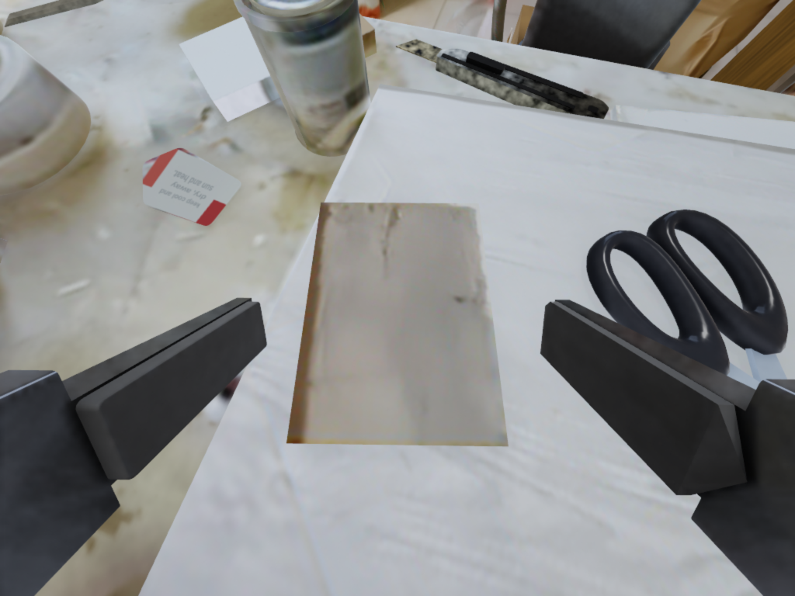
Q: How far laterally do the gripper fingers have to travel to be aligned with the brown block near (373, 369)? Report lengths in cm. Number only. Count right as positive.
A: -0.9
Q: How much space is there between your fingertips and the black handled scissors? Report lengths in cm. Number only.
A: 13.3
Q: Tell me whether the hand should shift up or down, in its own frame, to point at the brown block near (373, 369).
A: down
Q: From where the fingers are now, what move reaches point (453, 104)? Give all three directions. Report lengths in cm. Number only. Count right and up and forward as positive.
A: +3.4, +9.9, +14.0
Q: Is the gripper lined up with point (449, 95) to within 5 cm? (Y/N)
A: N.
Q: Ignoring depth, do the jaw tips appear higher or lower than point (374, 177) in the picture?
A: Lower.
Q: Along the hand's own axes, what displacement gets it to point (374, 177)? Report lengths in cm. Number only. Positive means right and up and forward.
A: -1.6, +5.0, +9.9
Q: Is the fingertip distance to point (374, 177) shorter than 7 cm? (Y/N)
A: N.
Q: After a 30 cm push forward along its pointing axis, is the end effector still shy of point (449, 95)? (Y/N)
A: N.
